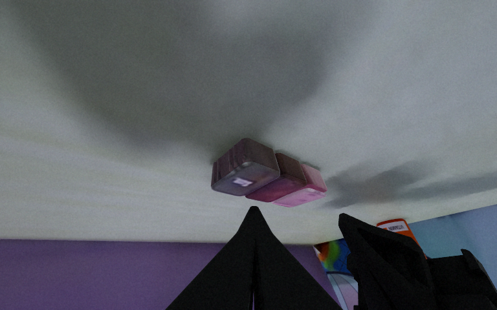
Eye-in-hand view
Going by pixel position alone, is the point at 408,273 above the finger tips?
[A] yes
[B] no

B

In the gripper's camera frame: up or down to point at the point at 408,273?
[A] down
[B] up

A

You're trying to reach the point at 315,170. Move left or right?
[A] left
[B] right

B

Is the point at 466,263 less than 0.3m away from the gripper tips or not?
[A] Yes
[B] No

A

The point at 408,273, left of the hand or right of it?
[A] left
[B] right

B

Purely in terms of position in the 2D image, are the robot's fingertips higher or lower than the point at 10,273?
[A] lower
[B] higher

B

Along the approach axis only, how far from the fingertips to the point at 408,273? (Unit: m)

0.010m.

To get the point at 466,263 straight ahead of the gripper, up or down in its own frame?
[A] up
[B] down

B

